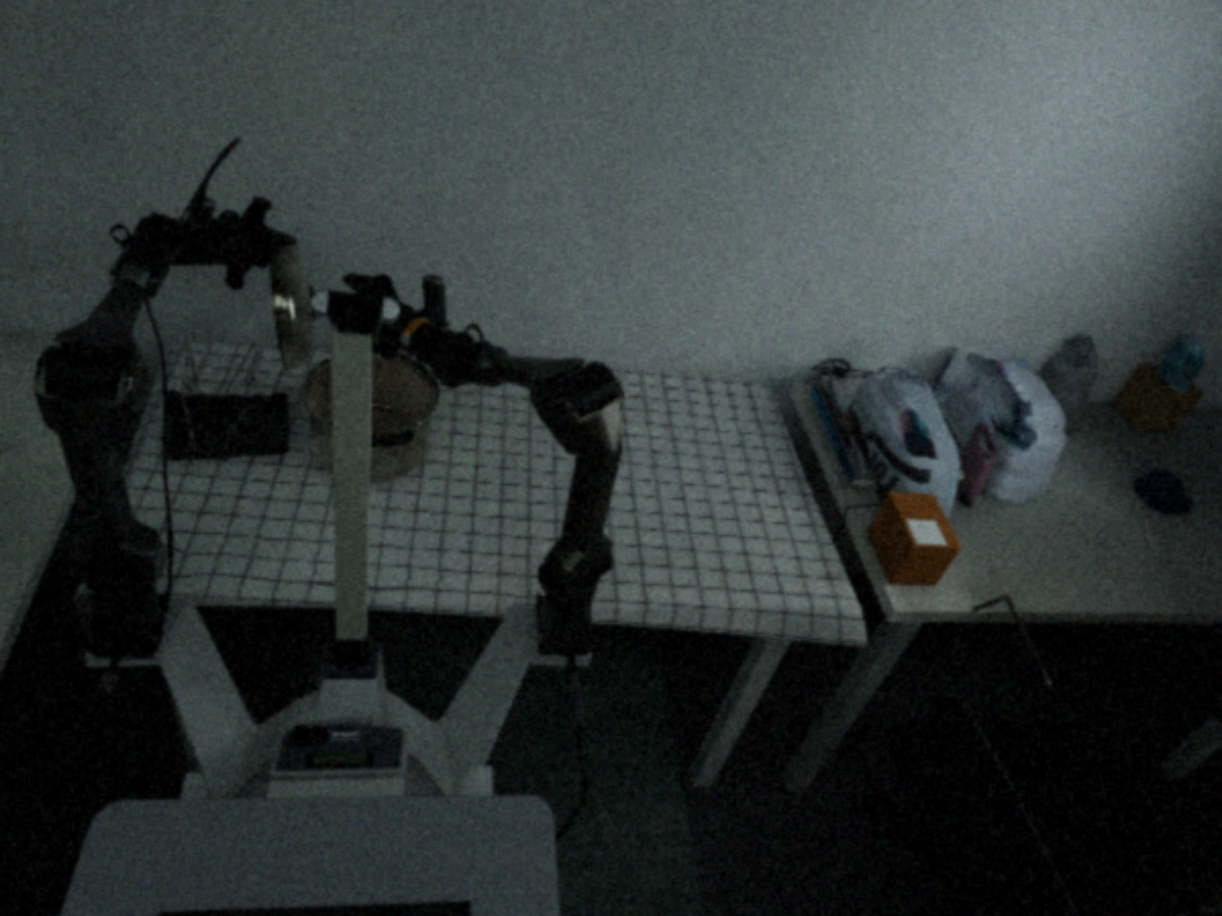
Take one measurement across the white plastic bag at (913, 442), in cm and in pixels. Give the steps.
Physical span ≈ 15.4 cm
Edge pixels: (869, 453), (950, 434)
Apparent span = √((950 − 869)² + (453 − 434)²) = 83 px
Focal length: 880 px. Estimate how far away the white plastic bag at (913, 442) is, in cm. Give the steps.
Depth = focal length × physical span ÷ apparent span = 880 × 15.4 ÷ 83 = 163.3 cm
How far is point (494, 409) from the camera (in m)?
1.698
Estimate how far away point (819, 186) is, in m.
1.624
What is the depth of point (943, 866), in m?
1.497
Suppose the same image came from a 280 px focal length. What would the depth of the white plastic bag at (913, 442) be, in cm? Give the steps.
Depth = focal length × physical span ÷ apparent span = 280 × 15.4 ÷ 83 = 52.0 cm
